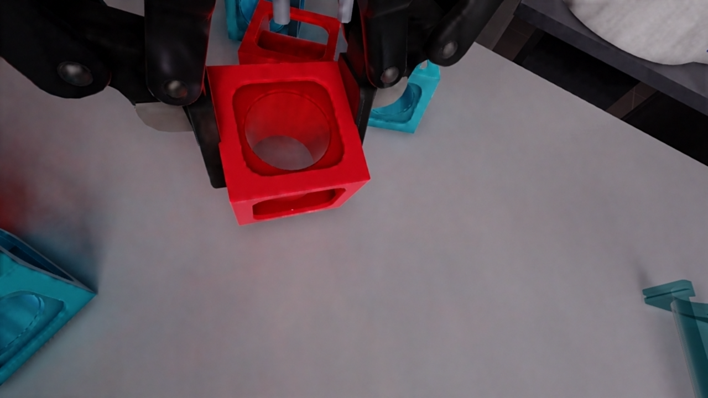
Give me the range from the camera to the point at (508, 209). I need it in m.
0.197 m.
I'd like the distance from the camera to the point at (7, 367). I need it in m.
0.112 m.
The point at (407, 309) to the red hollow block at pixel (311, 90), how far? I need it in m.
0.108 m.
